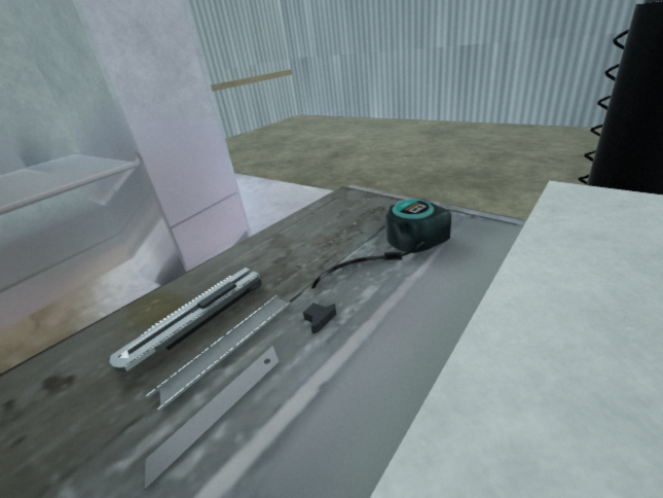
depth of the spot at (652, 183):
0.575 m
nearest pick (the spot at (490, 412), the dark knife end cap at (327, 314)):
The spot at (490, 412)
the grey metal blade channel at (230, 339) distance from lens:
0.313 m
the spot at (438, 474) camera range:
0.168 m
